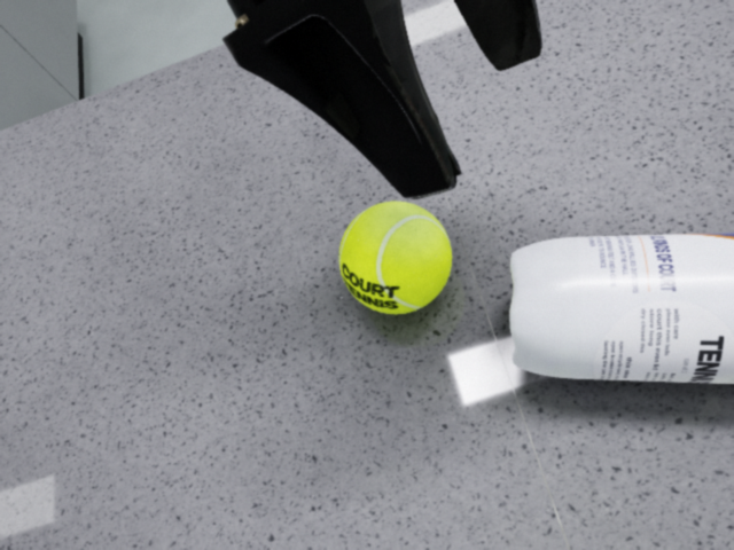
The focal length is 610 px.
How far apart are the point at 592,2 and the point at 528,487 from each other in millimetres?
346

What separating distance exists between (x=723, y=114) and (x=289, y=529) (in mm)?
367

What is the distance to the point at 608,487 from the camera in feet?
1.036

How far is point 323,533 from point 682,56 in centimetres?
38.2

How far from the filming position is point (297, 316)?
40.2 cm

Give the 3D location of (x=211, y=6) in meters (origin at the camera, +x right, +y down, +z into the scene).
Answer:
(-0.483, -0.836, 1.895)

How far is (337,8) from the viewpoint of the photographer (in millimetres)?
155

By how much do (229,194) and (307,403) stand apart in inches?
6.96

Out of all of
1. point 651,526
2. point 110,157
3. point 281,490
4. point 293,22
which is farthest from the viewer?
point 110,157

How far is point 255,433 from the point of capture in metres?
0.376

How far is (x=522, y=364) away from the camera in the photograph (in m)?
0.315

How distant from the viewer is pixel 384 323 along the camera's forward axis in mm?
385

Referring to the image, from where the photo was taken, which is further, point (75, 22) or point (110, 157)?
point (75, 22)

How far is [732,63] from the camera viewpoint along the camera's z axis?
0.398m

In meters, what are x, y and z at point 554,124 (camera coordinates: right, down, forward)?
(0.127, -0.102, 0.413)

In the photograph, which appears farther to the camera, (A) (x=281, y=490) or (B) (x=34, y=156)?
(B) (x=34, y=156)

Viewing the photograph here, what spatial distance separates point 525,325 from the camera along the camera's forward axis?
0.296 metres
